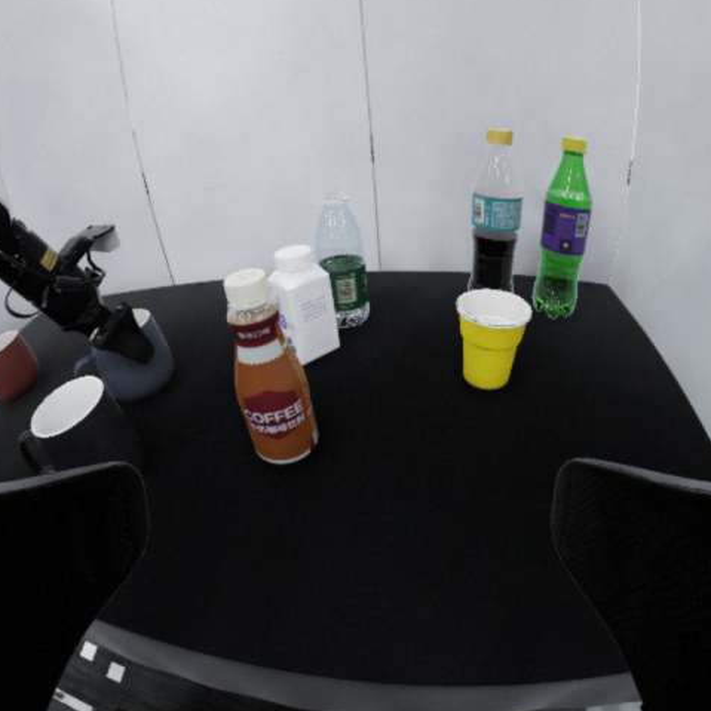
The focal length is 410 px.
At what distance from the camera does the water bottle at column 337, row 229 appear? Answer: 45.9 centimetres.
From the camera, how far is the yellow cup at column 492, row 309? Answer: 41.3 centimetres.
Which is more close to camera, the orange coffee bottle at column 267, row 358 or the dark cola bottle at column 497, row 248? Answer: The orange coffee bottle.
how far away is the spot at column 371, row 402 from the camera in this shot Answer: 40.5 centimetres.
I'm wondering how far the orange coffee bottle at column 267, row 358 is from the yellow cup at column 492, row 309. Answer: 24.5 centimetres.
